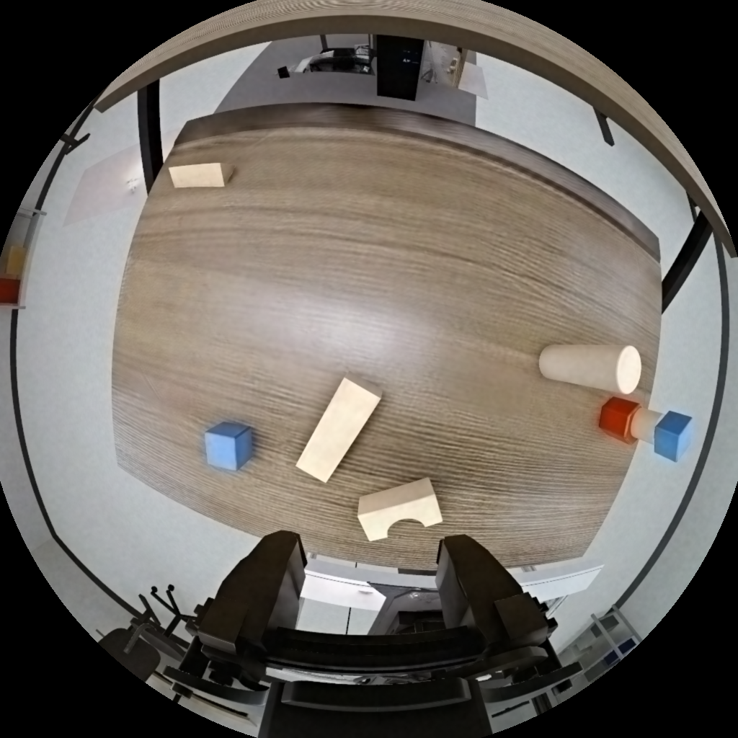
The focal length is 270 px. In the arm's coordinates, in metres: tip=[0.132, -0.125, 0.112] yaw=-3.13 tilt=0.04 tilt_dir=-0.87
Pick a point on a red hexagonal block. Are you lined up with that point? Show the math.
Red hexagonal block: pixel (622, 413)
Going straight down, the gripper lands at: (374, 441)
Error right in the picture ≈ 0.231 m
Error up in the picture ≈ 0.020 m
Picture right, in the arm's axes = (cos(yaw), sin(yaw)) = (cos(-3.13), sin(-3.13)) = (-1.000, -0.012)
Picture up, in the arm's axes = (-sin(yaw), cos(yaw)) = (0.012, -1.000)
Move = error right * picture right + error up * picture up = 0.231 * (-1.000, -0.012) + 0.020 * (0.012, -1.000) = (-0.231, -0.023) m
New position = tip + move = (0.132, -0.125) + (-0.231, -0.023) = (-0.099, -0.148) m
Length of the move = sqrt((-0.231)^2 + (-0.023)^2) = 0.232 m
Lined up (within 0.02 m)? 0.232 >= 0.02, so no
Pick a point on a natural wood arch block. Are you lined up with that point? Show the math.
Natural wood arch block: pixel (417, 492)
Going straight down, the gripper lands at: (374, 441)
Error right in the picture ≈ 0.035 m
Error up in the picture ≈ -0.036 m
Picture right, in the arm's axes = (cos(yaw), sin(yaw)) = (cos(-3.13), sin(-3.13)) = (-1.000, -0.012)
Picture up, in the arm's axes = (-sin(yaw), cos(yaw)) = (0.012, -1.000)
Move = error right * picture right + error up * picture up = 0.035 * (-1.000, -0.012) + (-0.036) * (0.012, -1.000) = (-0.035, 0.036) m
New position = tip + move = (0.132, -0.125) + (-0.035, 0.036) = (0.097, -0.089) m
Length of the move = sqrt((-0.035)^2 + 0.036^2) = 0.050 m
Lined up (within 0.02 m)? 0.050 >= 0.02, so no
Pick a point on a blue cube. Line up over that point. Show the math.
Blue cube: pixel (663, 430)
Going straight down, the gripper lands at: (374, 441)
Error right in the picture ≈ 0.235 m
Error up in the picture ≈ 0.017 m
Picture right, in the arm's axes = (cos(yaw), sin(yaw)) = (cos(-3.13), sin(-3.13)) = (-1.000, -0.012)
Picture up, in the arm's axes = (-sin(yaw), cos(yaw)) = (0.012, -1.000)
Move = error right * picture right + error up * picture up = 0.235 * (-1.000, -0.012) + 0.017 * (0.012, -1.000) = (-0.235, -0.020) m
New position = tip + move = (0.132, -0.125) + (-0.235, -0.020) = (-0.103, -0.145) m
Length of the move = sqrt((-0.235)^2 + (-0.020)^2) = 0.236 m
Lined up before moving (within 0.02 m)? 0.236 >= 0.02, so no
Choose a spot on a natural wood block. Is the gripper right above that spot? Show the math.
Natural wood block: pixel (323, 455)
Going straight down, the gripper lands at: (374, 441)
Error right in the picture ≈ -0.038 m
Error up in the picture ≈ -0.011 m
Picture right, in the arm's axes = (cos(yaw), sin(yaw)) = (cos(-3.13), sin(-3.13)) = (-1.000, -0.012)
Picture up, in the arm's axes = (-sin(yaw), cos(yaw)) = (0.012, -1.000)
Move = error right * picture right + error up * picture up = -0.038 * (-1.000, -0.012) + (-0.011) * (0.012, -1.000) = (0.038, 0.011) m
New position = tip + move = (0.132, -0.125) + (0.038, 0.011) = (0.170, -0.114) m
Length of the move = sqrt(0.038^2 + 0.011^2) = 0.040 m
Lined up (within 0.02 m)? 0.040 >= 0.02, so no
